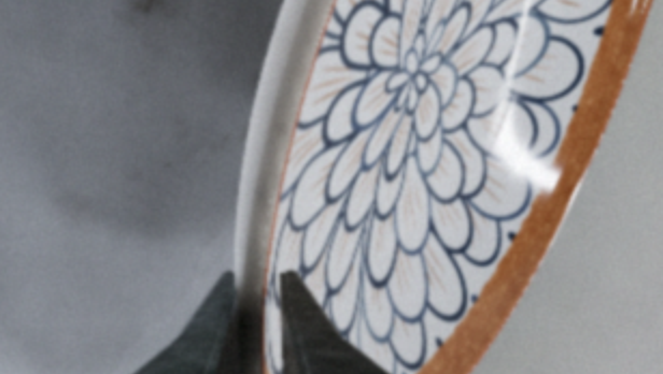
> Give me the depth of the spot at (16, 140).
The spot at (16, 140) sits about 16.0 cm away.
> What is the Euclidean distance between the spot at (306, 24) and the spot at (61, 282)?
Around 11.0 cm.
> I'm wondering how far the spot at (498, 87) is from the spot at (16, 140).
It comes to 15.0 cm.
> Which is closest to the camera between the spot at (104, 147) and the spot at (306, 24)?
The spot at (306, 24).
